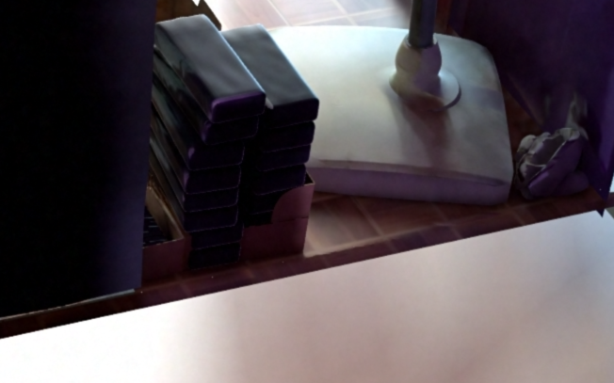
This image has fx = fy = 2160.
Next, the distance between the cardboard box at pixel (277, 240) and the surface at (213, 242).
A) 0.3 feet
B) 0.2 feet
A) 0.3 feet
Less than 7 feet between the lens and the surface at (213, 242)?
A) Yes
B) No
B) No
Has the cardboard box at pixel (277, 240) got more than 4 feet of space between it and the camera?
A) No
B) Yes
B) Yes
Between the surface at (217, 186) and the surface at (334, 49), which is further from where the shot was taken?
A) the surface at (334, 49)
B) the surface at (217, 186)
A) the surface at (334, 49)
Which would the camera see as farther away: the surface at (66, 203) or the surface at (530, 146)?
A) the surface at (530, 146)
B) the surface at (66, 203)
A) the surface at (530, 146)
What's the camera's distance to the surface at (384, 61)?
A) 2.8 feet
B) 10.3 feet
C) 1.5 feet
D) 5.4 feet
B) 10.3 feet
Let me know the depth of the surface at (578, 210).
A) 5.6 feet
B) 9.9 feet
B) 9.9 feet
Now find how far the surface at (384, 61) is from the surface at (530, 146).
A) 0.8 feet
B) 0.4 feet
A) 0.8 feet
